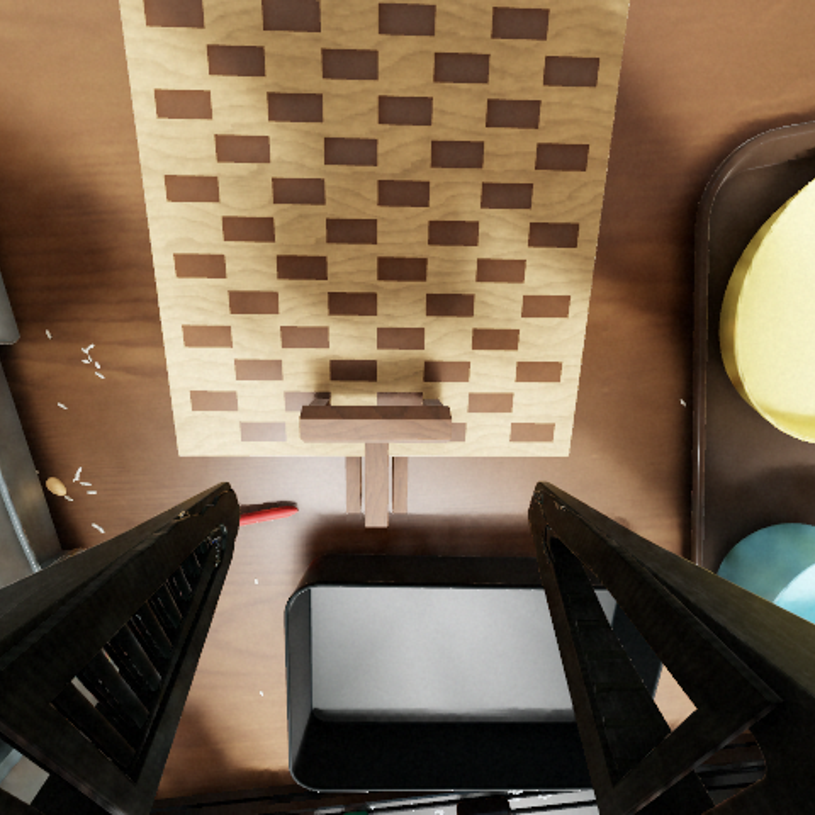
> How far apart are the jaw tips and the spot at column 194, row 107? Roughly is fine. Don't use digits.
seventeen centimetres
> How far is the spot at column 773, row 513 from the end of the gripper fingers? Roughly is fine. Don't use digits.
thirty-five centimetres
